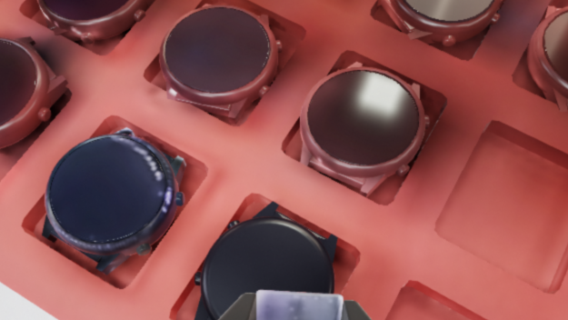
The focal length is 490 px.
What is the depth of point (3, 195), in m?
0.190
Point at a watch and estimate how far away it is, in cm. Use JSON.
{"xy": [361, 131], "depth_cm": 19.3}
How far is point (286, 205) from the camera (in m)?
0.189
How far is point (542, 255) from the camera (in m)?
0.193
